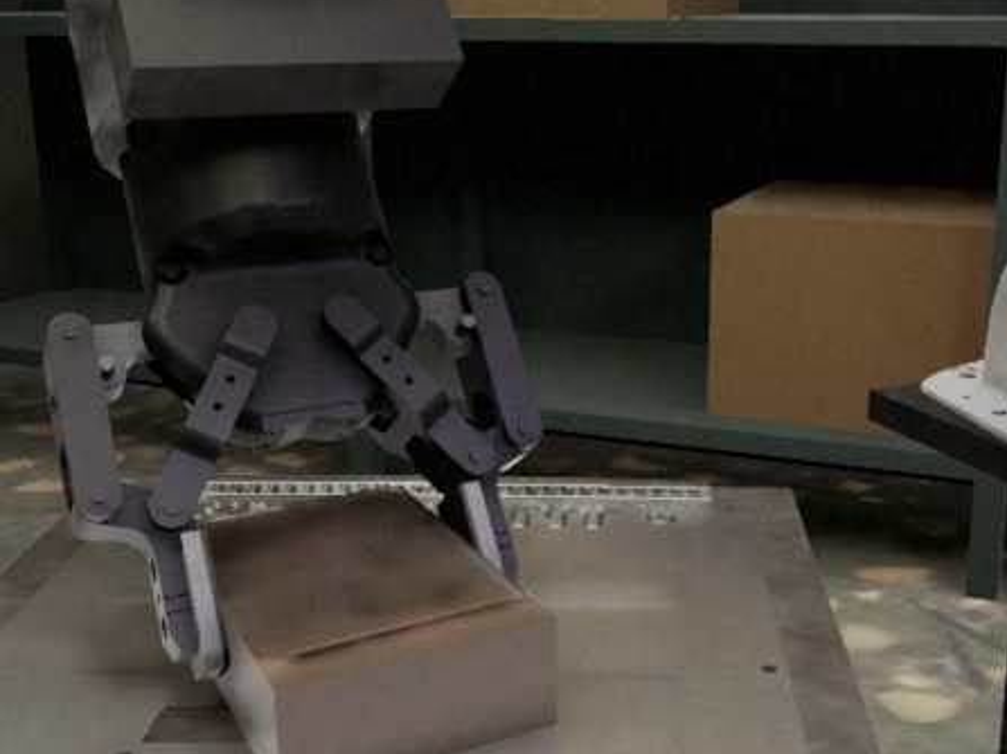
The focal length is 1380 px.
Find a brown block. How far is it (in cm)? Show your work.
Location: (384, 620)
Opposite edges: (229, 664), (544, 608)
Size in pixels = √((544 − 229)² + (664 − 608)²) = 320 px
Real size ≈ 8.3 cm
Distance = focal length × real size / size in pixels = 1380 × 8.3 / 320 = 35.8 cm
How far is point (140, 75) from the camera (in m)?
0.35
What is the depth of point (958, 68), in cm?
210.7
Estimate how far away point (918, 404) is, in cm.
52.7
